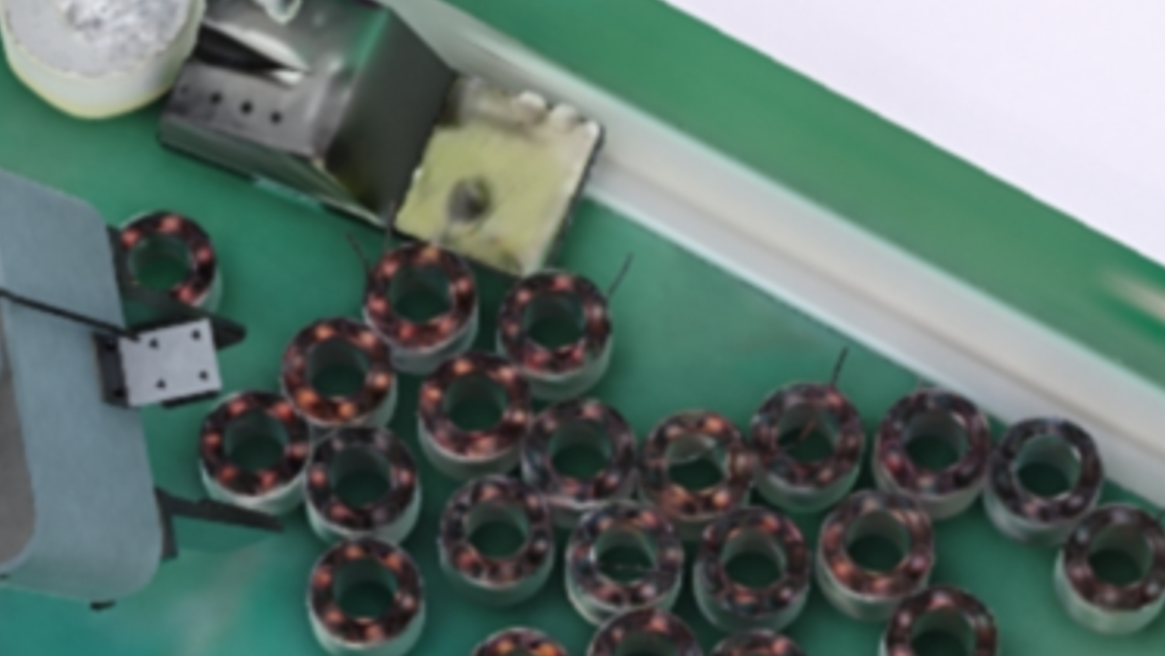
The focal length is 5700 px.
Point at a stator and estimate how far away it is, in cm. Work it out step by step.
Location: (254, 420)
Opposite edges: (200, 434), (312, 462)
Size in the image = √((312 − 200)² + (462 − 434)²) = 115 px
True size ≈ 4.5 cm
Distance = focal length × true size ÷ size in the image = 5700 × 4.5 ÷ 115 = 223.0 cm
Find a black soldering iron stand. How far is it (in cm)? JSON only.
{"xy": [370, 95], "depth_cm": 223.9}
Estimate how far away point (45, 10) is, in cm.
228.8
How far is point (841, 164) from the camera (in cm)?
229.8
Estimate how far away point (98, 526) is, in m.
2.065
